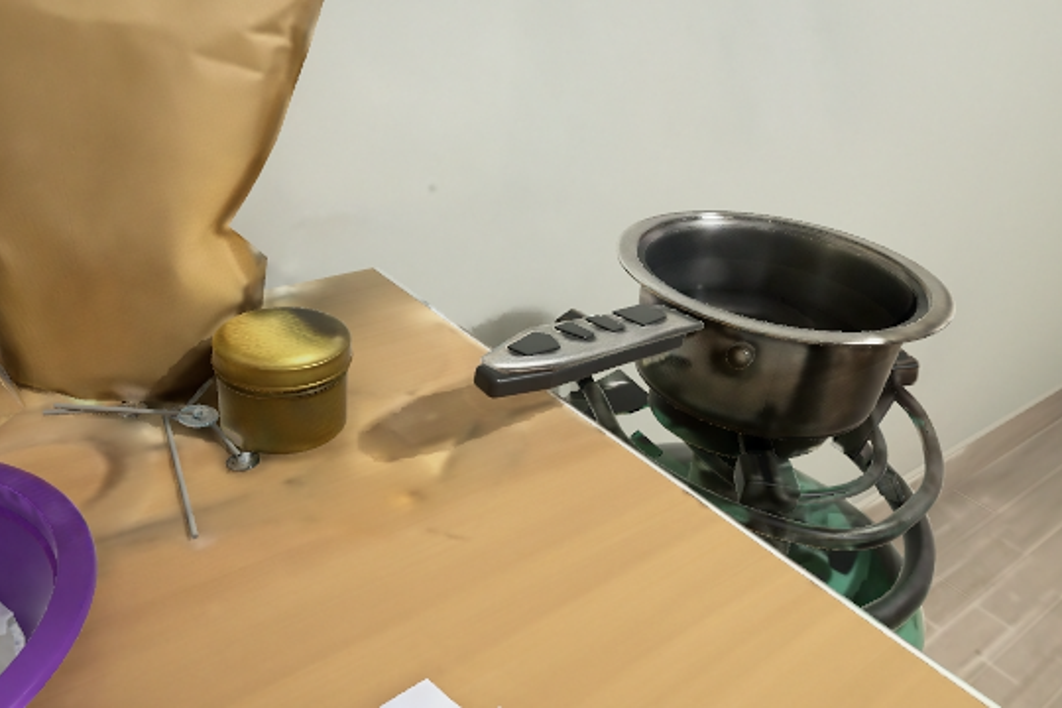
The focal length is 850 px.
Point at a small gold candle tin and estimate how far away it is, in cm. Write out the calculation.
Location: (303, 415)
Edges: (220, 413), (347, 411)
Span in pixels = √((347 - 220)² + (413 - 411)²) = 127 px
True span ≈ 6.3 cm
Distance from the camera = focal length · true span / span in pixels = 850 · 6.3 / 127 = 42.2 cm
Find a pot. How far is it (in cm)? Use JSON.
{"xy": [750, 351], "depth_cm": 47.9}
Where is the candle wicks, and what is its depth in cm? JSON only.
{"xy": [207, 417], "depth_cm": 43.1}
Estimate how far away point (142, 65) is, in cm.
37.4
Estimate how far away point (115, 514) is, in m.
0.371
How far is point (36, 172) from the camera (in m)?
0.379
